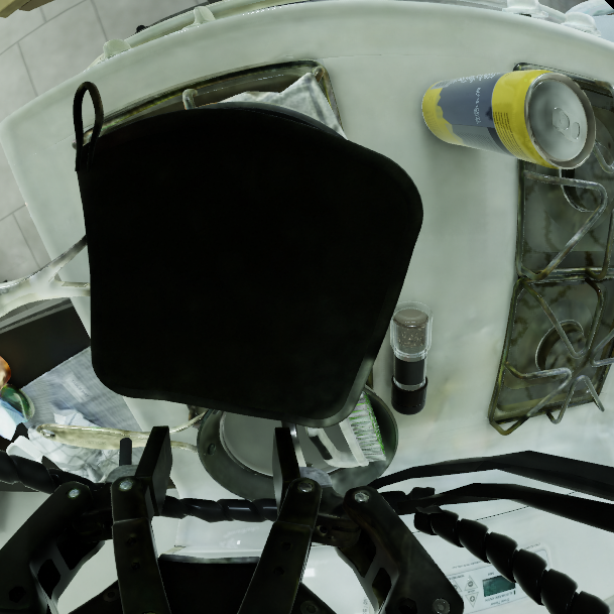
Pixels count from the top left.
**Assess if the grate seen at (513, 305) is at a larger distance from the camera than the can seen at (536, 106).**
yes

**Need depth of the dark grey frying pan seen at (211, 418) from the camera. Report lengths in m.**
approx. 0.338 m

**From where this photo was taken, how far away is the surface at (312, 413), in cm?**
approx. 22.8 cm

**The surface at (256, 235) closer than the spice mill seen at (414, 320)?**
yes

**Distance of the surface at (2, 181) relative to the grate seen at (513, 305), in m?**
approx. 1.566 m

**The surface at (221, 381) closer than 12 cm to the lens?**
no

